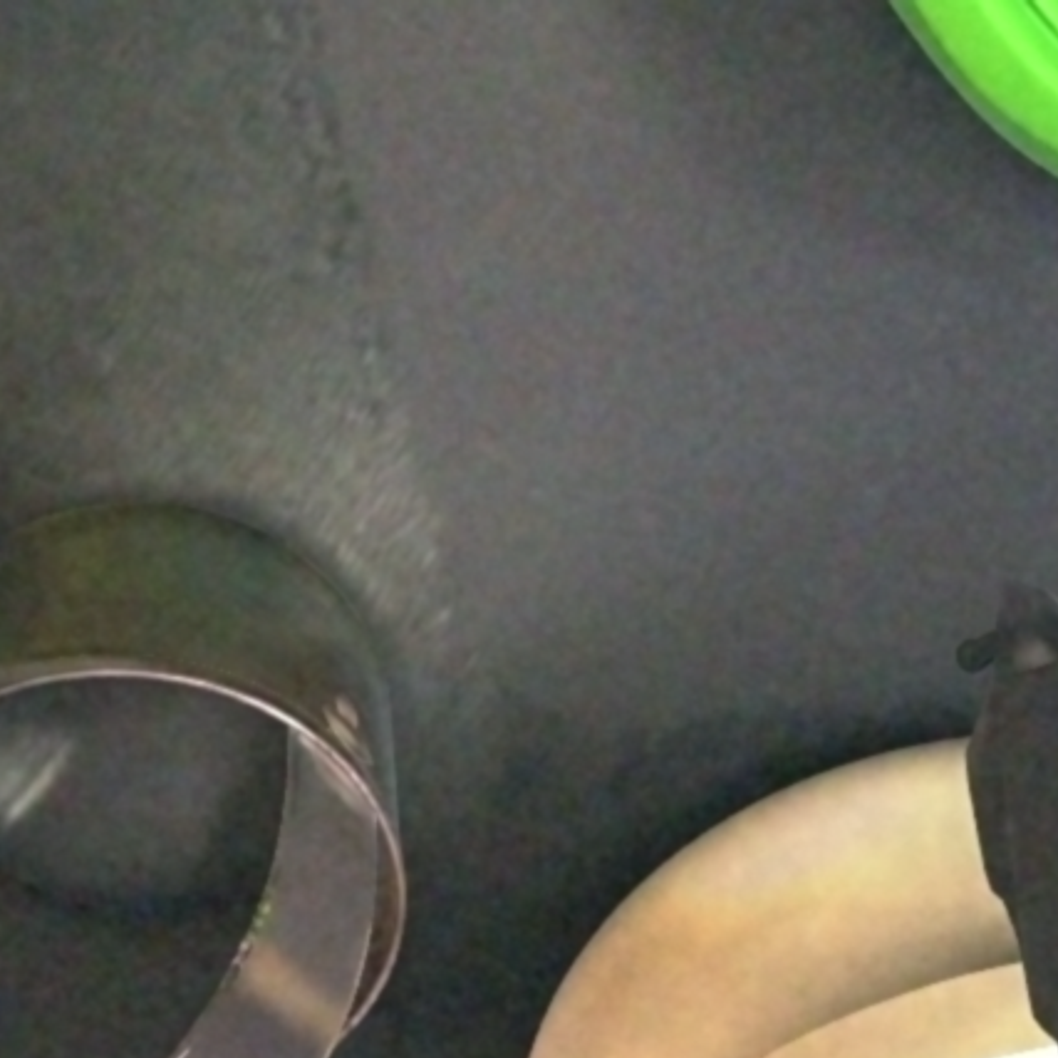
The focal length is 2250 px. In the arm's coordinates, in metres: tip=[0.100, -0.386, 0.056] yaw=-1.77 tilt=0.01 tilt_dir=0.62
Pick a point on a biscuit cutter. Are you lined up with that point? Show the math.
Biscuit cutter: pixel (256, 970)
Spot straight below the gripper: (330, 100)
Gap right in the image ≈ -0.007 m
Gap up in the image ≈ -0.052 m
Image right, in the arm's axes = (cos(yaw), sin(yaw)) = (cos(-1.77), sin(-1.77)) = (-0.198, -0.980)
Image up, in the arm's axes = (-sin(yaw), cos(yaw)) = (0.980, -0.198)
Move = gap right × image right + gap up × image up = -0.007 × (-0.198, -0.980) + (-0.052) × (0.980, -0.198) = (-0.050, 0.017) m
Goal = tip + move = (0.100, -0.386) + (-0.050, 0.017) = (0.050, -0.369) m
Length of the move = √((-0.050)² + 0.017²) = 0.053 m
Lined up (within 0.02 m)? 0.053 ≥ 0.02, so no
